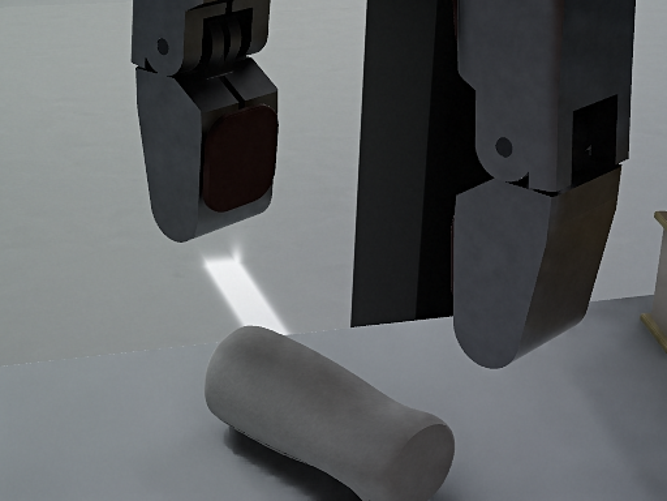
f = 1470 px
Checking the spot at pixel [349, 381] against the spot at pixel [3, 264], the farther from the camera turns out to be the spot at pixel [3, 264].
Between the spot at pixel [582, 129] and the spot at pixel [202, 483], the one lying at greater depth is the spot at pixel [202, 483].
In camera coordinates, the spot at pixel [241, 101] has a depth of 442 mm.
